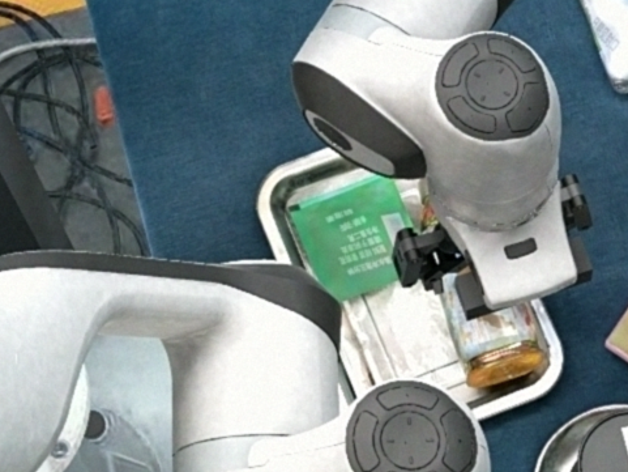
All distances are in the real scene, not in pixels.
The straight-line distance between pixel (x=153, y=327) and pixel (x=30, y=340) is 0.14 m.
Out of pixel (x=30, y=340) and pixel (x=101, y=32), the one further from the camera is pixel (x=101, y=32).
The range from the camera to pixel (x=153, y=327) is 1.13 m.
